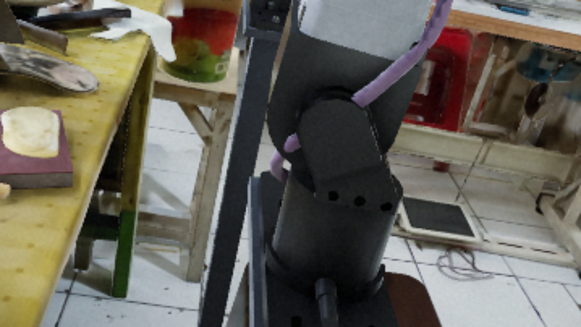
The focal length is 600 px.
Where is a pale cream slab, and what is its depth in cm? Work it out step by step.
Location: (31, 130)
Edges: (3, 132), (59, 132)
Apparent span = 59 - 3 = 56 px
True span ~ 4.0 cm
Distance from the camera = focal length * true span / apparent span = 600 * 4.0 / 56 = 42.9 cm
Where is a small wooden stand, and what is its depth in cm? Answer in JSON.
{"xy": [183, 224], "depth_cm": 157.2}
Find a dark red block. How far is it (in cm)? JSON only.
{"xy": [38, 177], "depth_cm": 41.6}
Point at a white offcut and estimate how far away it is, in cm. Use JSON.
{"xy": [165, 49], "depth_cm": 80.1}
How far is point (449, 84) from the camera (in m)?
2.193
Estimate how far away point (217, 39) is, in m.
1.239
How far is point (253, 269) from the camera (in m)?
0.351
